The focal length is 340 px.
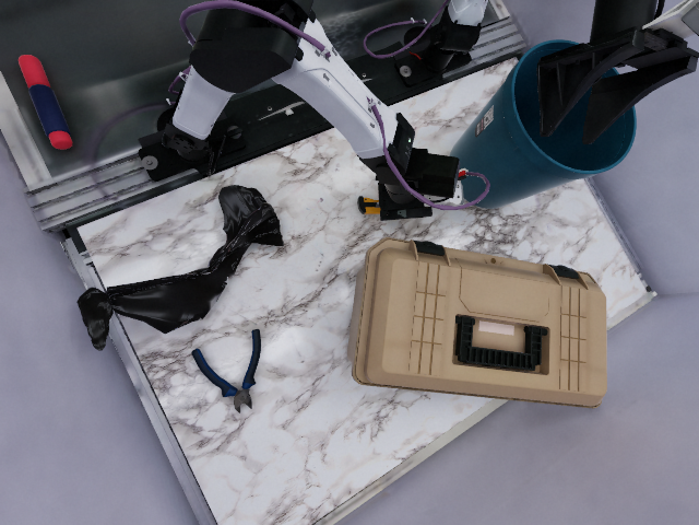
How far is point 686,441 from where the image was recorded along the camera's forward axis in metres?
0.476

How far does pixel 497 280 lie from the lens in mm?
563

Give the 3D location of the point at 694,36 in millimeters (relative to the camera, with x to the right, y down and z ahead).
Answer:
(655, -428, 655)

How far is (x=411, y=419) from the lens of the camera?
71.9 cm

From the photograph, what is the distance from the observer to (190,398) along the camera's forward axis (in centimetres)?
64.5

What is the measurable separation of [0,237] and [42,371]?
22.2 centimetres

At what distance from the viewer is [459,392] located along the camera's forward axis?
54.8 cm

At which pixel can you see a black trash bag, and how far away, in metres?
(194, 298), 0.624 metres

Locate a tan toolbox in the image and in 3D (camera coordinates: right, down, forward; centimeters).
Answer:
[434,336], at (12.9, 11.3, 52.7)

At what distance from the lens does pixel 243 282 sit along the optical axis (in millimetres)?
695

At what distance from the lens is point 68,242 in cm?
68.5

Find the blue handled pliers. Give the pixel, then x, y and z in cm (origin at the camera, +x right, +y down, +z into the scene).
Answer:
[226, 387], at (-22.9, 23.3, 64.2)

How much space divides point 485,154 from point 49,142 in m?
0.838

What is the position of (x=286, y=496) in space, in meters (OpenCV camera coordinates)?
(-0.119, 0.440, 0.651)

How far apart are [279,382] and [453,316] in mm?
365

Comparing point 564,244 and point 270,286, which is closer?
point 270,286

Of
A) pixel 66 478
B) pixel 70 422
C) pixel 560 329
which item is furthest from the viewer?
pixel 560 329

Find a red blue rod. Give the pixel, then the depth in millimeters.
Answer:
[54,121], 638 millimeters

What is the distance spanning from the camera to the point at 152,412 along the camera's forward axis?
66.8cm

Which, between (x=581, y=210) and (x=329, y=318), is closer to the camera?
(x=329, y=318)

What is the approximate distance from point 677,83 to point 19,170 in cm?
132.7
